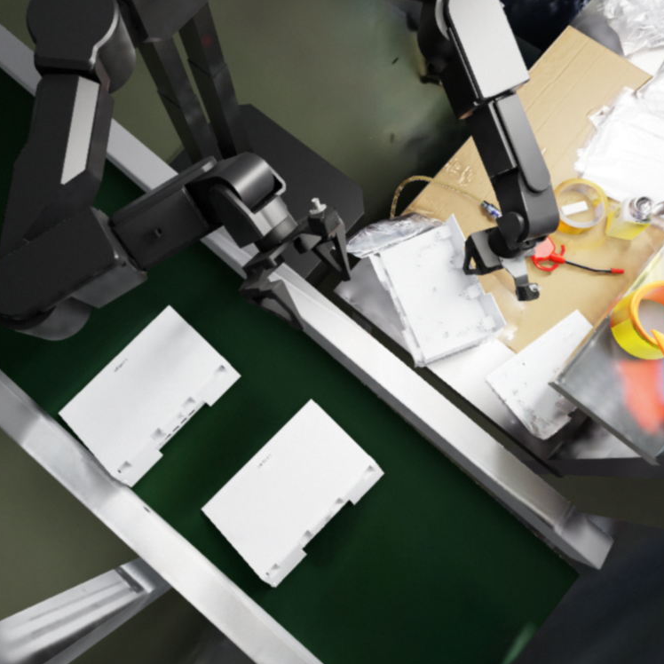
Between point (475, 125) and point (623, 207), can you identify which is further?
point (623, 207)

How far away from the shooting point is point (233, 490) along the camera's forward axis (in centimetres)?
88.8

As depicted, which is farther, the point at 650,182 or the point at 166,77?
the point at 650,182

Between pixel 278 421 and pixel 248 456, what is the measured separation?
0.225 ft

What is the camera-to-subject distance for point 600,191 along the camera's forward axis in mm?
1256

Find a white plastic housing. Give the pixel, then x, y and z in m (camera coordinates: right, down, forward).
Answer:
(320,461), at (-0.020, 0.188, 0.895)

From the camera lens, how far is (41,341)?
34.90 inches

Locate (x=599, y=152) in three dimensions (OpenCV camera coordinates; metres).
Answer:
(0.544, -0.369, 1.304)

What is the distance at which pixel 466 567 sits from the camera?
92.6 cm

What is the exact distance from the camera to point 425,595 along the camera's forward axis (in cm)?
91.4

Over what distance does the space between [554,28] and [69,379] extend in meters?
1.583

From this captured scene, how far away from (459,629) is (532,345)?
547 mm

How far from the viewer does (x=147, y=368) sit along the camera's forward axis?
34.82 inches

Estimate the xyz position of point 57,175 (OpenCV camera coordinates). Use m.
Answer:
(-0.345, -0.196, 0.736)

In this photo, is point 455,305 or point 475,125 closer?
point 475,125

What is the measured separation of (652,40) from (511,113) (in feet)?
2.100

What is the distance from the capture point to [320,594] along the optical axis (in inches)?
35.22

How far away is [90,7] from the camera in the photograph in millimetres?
757
